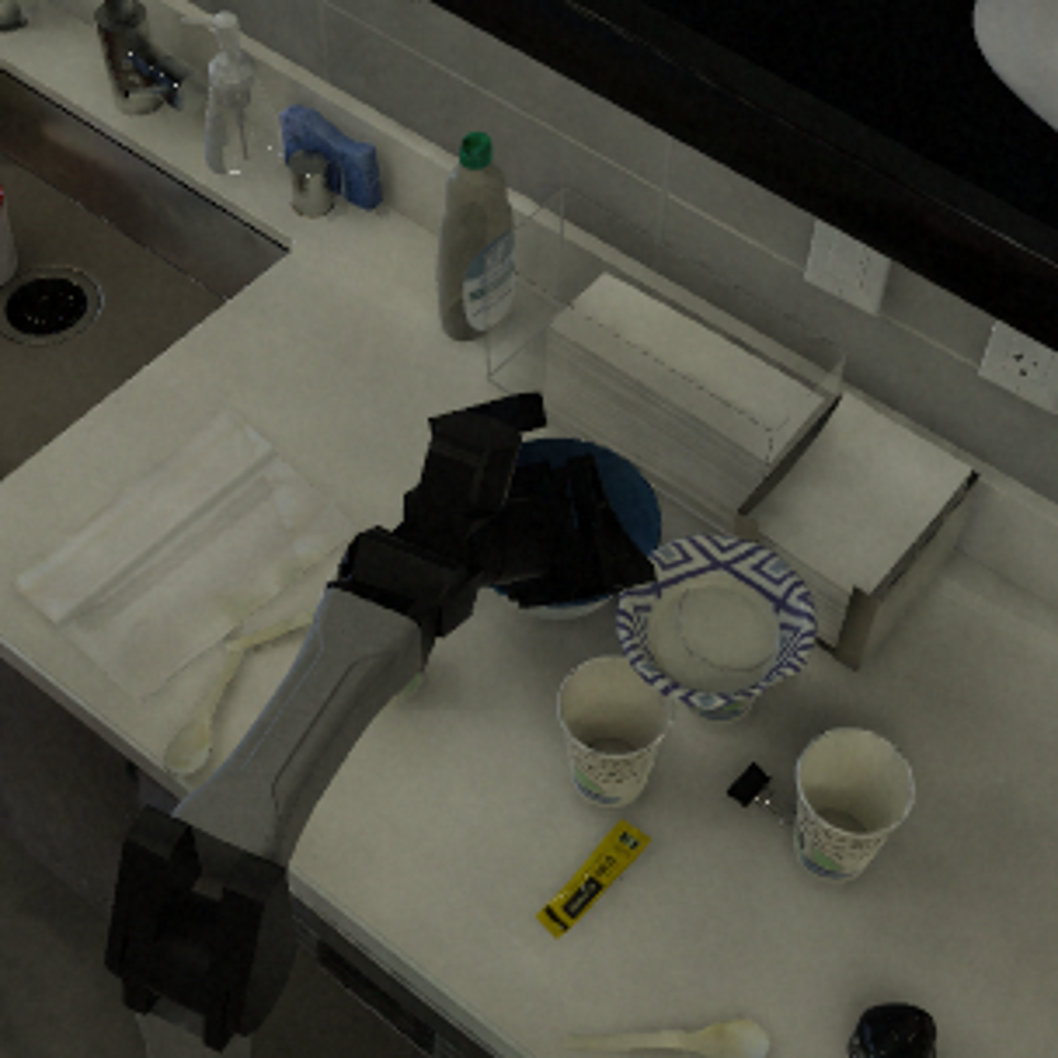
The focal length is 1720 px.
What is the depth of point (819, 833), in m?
1.27
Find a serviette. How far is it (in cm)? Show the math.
Location: (861, 534)
Endpoints: (804, 452), (915, 541)
Size in pixels = √((915 − 804)² + (541 − 452)²) = 142 px
Real size ≈ 12.4 cm
Distance from the camera = focal length × real size ÷ size in pixels = 1720 × 12.4 ÷ 142 = 150.2 cm
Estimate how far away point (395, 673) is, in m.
1.05
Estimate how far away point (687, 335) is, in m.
1.51
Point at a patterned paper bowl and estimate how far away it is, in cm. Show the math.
Location: (743, 624)
Endpoints: (628, 660), (800, 575)
Size in pixels = √((800 − 628)² + (660 − 575)²) = 192 px
Real size ≈ 15.1 cm
Distance from the camera = focal length × real size ÷ size in pixels = 1720 × 15.1 ÷ 192 = 135.3 cm
